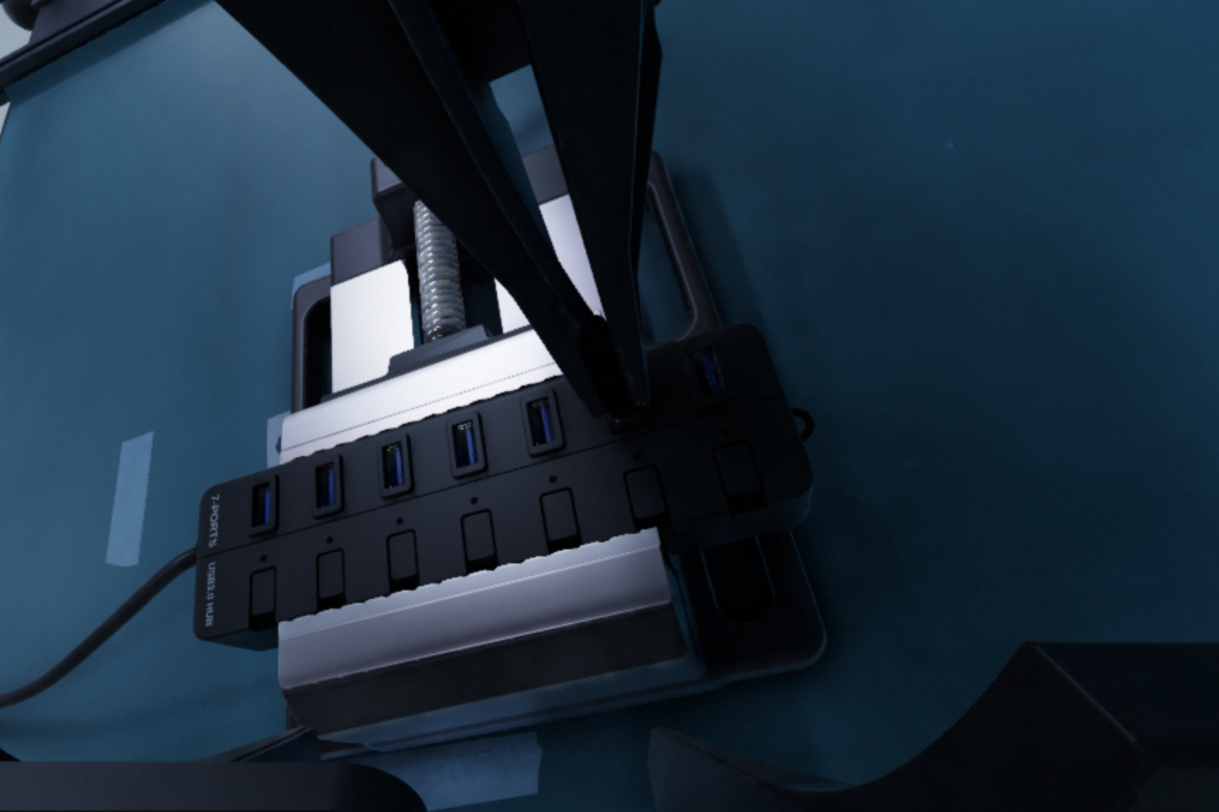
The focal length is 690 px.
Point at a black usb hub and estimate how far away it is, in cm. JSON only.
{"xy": [495, 475], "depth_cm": 17.3}
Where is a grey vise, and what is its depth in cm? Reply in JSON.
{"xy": [533, 663], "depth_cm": 15.7}
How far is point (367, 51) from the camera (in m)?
0.091
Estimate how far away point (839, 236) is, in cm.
22.8
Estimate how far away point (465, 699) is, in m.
0.163
